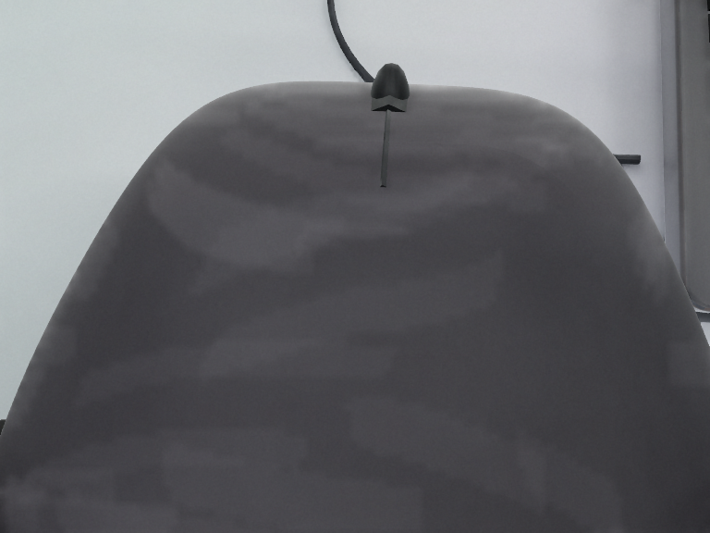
Estimate the camera's range to point (134, 203). [centimeters] Roughly is fine. -> Its depth is about 9 cm.
Camera distance of point (646, 463)? [centimeters] Roughly is fine. -> Somewhere near 6 cm.
camera distance: point (545, 142) less than point (633, 474)? Reply YES or NO. -> NO.
What's the depth of point (271, 365) in this frame? [centimeters] Roughly is fine. -> Estimated at 6 cm.
I want to know how far point (474, 378) is from the camera. [centimeters] Roughly is fine. -> The depth is 6 cm.
In three-dimensional space, how far apart are point (474, 378) and point (545, 142)? [centimeters] Roughly is fine. -> They're about 4 cm apart.
depth of point (395, 313)
[centimeters] Roughly is fine. -> About 7 cm.
